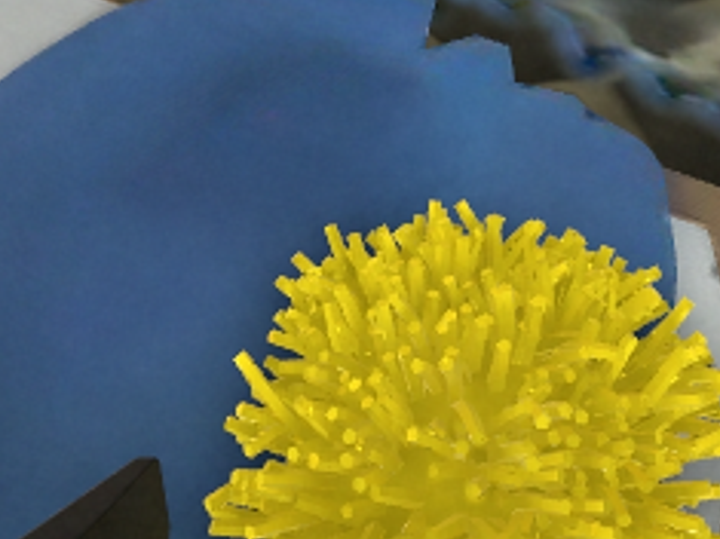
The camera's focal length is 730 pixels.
The camera depth at point (476, 427) is twelve centimetres.
The camera depth at the yellow pompom at (510, 451) is twelve centimetres.
The camera depth at point (553, 197) is nineteen centimetres.
The camera depth at point (50, 173) is twenty-one centimetres.
